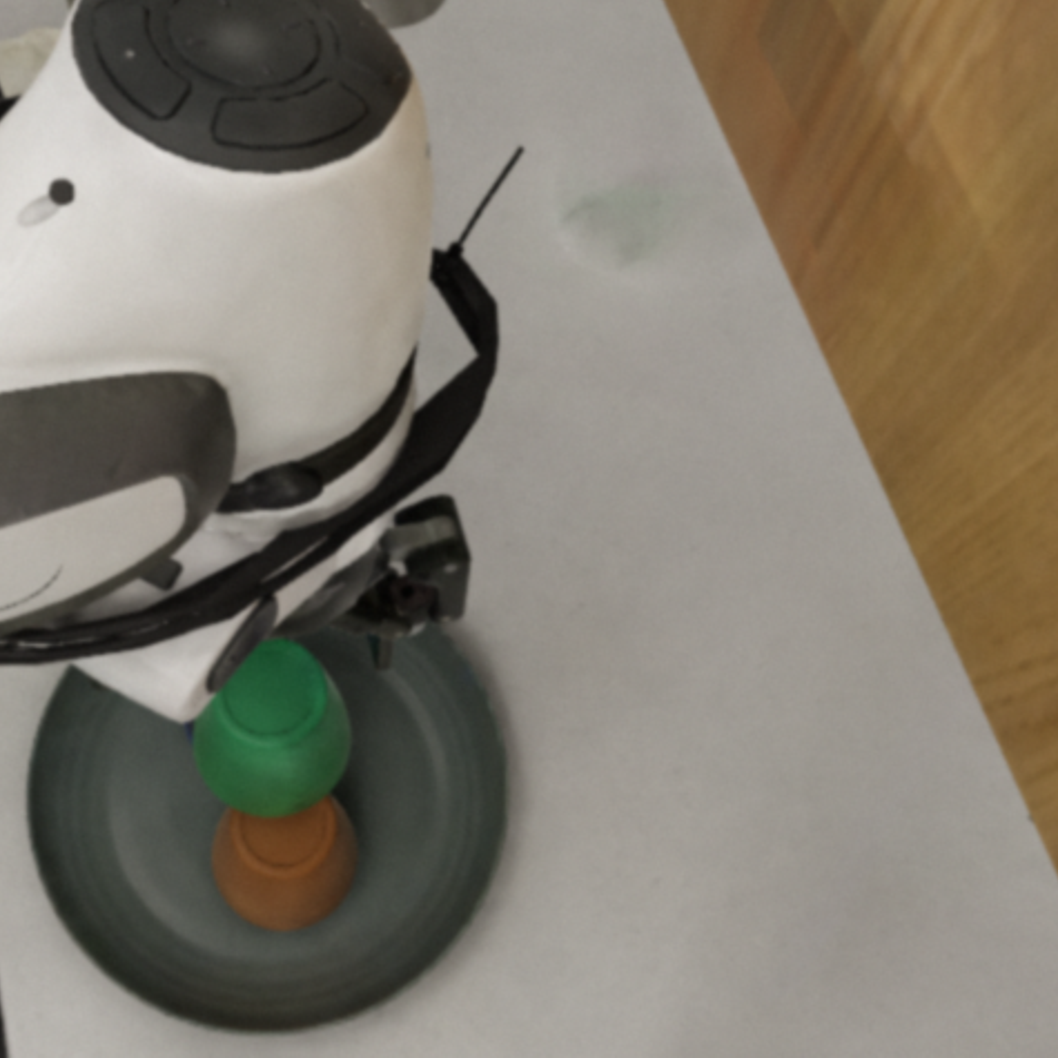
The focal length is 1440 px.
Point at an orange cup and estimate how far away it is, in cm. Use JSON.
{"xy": [252, 874], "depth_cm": 68.2}
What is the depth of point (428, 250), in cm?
33.5
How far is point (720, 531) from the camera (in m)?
0.85
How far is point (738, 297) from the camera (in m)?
0.92
